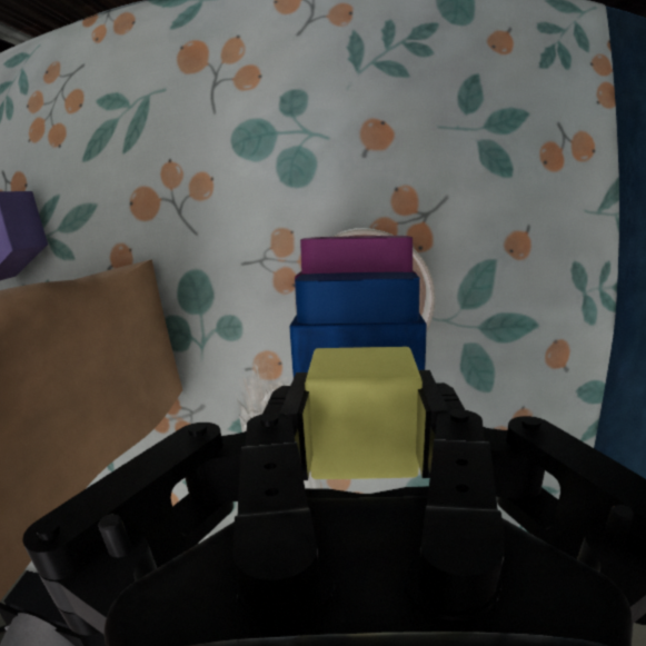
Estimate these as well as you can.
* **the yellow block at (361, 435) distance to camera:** 13.7 cm
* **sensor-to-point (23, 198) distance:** 30.9 cm
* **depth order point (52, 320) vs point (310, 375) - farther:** point (52, 320)
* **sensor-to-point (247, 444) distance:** 10.2 cm
